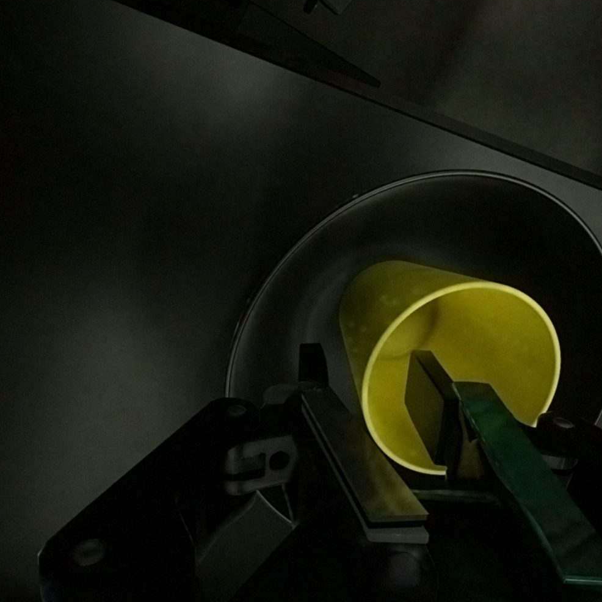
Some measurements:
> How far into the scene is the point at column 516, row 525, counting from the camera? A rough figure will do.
3 inches
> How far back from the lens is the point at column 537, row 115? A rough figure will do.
39 inches
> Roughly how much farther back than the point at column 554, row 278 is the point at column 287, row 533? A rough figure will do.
3 inches
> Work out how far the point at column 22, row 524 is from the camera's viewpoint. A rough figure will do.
10 inches
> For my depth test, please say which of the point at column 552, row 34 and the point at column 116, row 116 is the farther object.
the point at column 552, row 34
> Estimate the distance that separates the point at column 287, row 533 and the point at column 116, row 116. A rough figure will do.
10 inches
